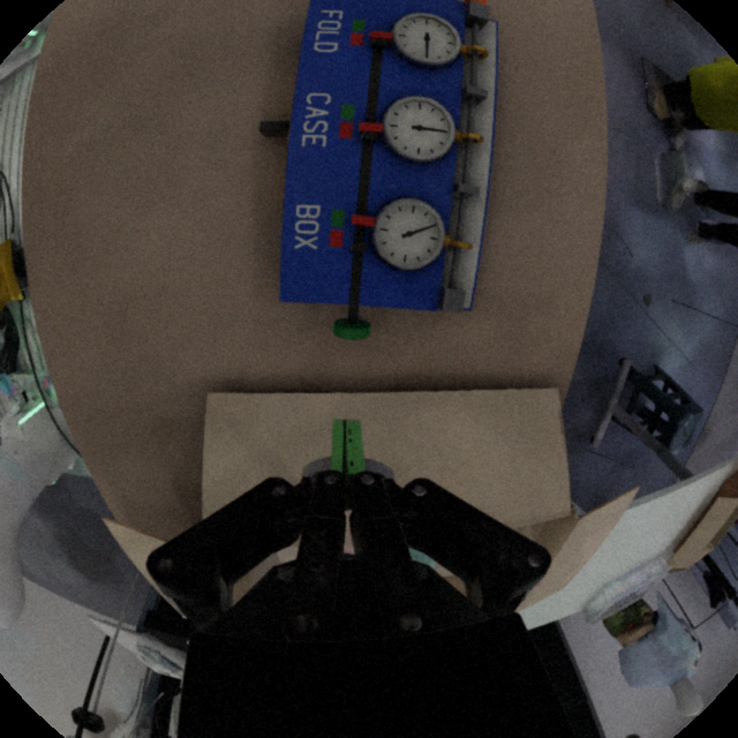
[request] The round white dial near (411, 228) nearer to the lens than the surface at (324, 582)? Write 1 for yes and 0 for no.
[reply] 0
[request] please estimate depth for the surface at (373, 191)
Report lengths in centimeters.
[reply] About 18.5 cm.
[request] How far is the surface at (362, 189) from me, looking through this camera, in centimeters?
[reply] Depth: 18.4 cm.
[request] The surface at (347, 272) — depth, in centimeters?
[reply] Its depth is about 20.6 cm.
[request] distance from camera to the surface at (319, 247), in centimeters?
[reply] The surface at (319, 247) sits about 19.8 cm away.
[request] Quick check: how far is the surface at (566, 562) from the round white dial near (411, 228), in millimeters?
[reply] Looks like 414 mm.
